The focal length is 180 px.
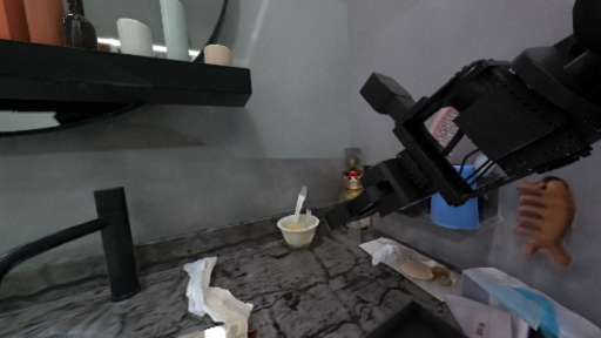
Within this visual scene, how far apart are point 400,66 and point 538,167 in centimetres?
40.3

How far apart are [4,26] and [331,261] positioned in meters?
0.624

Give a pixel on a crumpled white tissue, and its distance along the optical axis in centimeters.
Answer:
(201,299), 30.4 centimeters

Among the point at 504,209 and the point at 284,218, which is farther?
the point at 284,218

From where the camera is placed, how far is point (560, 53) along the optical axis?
0.467 feet

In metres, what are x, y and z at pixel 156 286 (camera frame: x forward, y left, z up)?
(0.365, 0.285, -0.234)

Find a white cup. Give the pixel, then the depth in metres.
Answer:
[297,241], 0.446 metres

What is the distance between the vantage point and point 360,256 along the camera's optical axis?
0.425 m

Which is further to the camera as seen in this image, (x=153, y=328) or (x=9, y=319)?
(x=9, y=319)

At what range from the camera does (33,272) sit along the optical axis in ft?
1.087

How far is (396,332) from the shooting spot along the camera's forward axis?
246mm

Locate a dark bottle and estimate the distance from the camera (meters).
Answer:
(86, 39), 0.269 meters

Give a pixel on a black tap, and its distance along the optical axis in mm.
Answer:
(109, 227), 321 mm

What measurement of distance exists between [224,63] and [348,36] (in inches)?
17.40

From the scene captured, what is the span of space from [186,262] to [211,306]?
0.187m

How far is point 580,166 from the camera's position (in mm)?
237

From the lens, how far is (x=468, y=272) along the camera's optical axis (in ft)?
0.937

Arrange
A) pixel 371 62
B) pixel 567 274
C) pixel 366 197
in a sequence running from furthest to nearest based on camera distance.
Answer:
pixel 371 62
pixel 567 274
pixel 366 197

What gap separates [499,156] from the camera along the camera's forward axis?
0.144 meters

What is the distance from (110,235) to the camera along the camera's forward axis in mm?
322

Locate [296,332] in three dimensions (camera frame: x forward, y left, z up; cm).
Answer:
(25.7, 0.6, -22.9)
